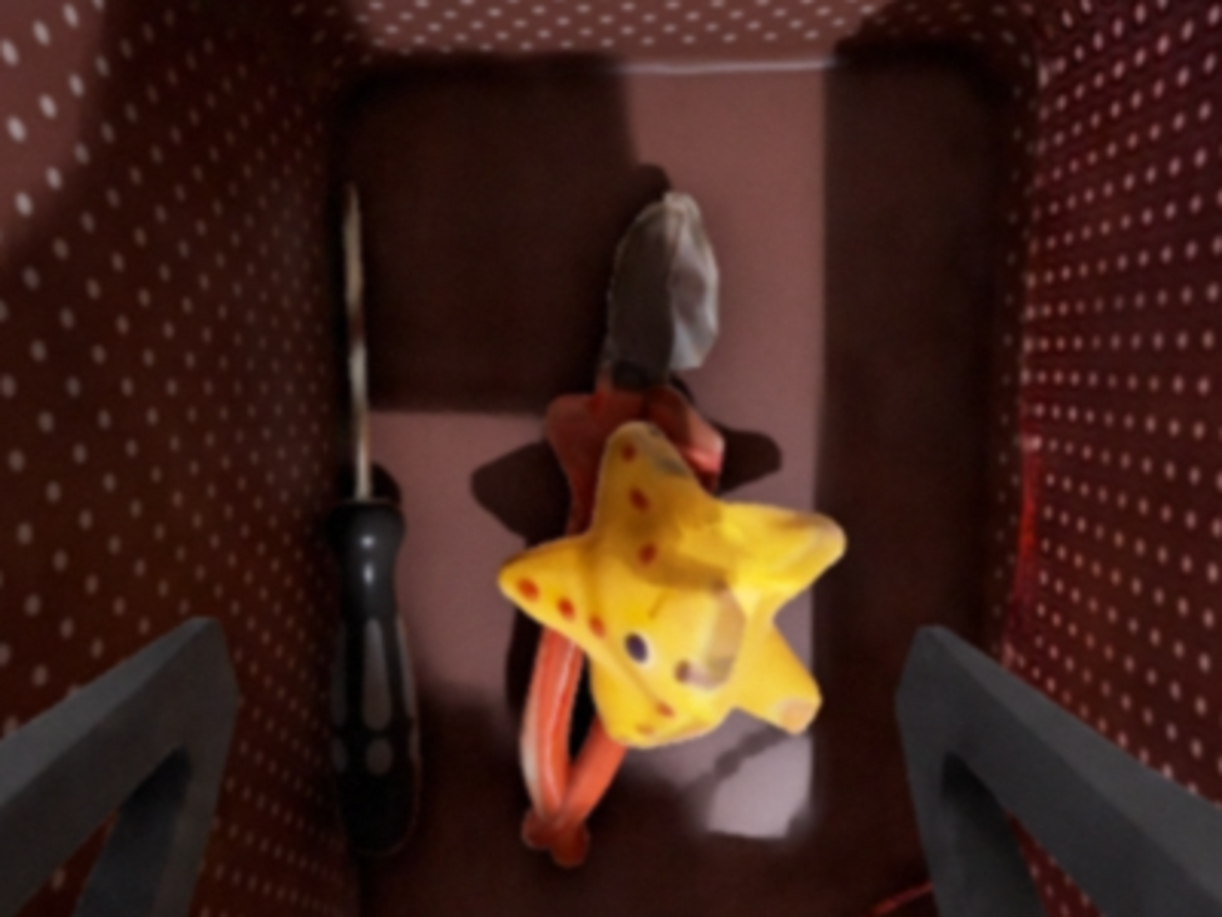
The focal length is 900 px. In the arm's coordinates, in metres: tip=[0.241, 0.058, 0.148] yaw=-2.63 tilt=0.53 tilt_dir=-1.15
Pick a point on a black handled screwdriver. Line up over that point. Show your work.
Black handled screwdriver: at (365, 771)
Going straight down, the gripper lands at: (552, 559)
Error right in the picture: about -0.041 m
Error up in the picture: about -0.053 m
Picture right, in the arm's axes = (cos(yaw), sin(yaw)) = (cos(-2.63), sin(-2.63)) = (-0.872, -0.490)
Picture up, in the arm's axes = (-sin(yaw), cos(yaw)) = (0.490, -0.872)
Move = error right * picture right + error up * picture up = -0.041 * (-0.872, -0.490) + (-0.053) * (0.490, -0.872) = (0.010, 0.066) m
Target = tip + move = (0.241, 0.058) + (0.010, 0.066) = (0.251, 0.124) m
Distance to move = sqrt(0.010^2 + 0.066^2) = 0.067 m
Already lined up (within 0.02 m)? 0.067 >= 0.02, so no
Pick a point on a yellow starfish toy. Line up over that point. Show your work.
Yellow starfish toy: at (682, 594)
Going straight down, the gripper lands at: (552, 559)
Error right in the picture: about 0.024 m
Error up in the picture: about -0.003 m
Picture right, in the arm's axes = (cos(yaw), sin(yaw)) = (cos(-2.63), sin(-2.63)) = (-0.872, -0.490)
Picture up, in the arm's axes = (-sin(yaw), cos(yaw)) = (0.490, -0.872)
Move = error right * picture right + error up * picture up = 0.024 * (-0.872, -0.490) + (-0.003) * (0.490, -0.872) = (-0.022, -0.009) m
Target = tip + move = (0.241, 0.058) + (-0.022, -0.009) = (0.219, 0.049) m
Distance to move = sqrt((-0.022)^2 + (-0.009)^2) = 0.024 m
Already lined up (within 0.02 m)? 0.024 >= 0.02, so no
